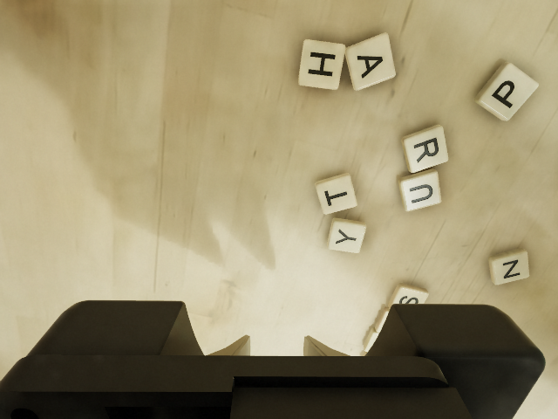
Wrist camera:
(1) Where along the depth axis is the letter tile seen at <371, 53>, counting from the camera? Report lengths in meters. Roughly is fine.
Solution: Around 0.13m.
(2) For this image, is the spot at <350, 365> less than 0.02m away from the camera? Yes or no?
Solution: no
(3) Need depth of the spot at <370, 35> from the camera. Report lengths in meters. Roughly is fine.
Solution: Depth: 0.14m.
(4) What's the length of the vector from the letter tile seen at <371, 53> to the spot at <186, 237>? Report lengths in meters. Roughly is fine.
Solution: It comes to 0.14m.
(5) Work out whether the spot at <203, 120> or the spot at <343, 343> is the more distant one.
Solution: The spot at <343, 343> is deeper.
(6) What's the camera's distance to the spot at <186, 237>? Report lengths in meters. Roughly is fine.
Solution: I'd estimate 0.18m.
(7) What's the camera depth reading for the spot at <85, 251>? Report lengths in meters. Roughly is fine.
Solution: Depth: 0.19m.
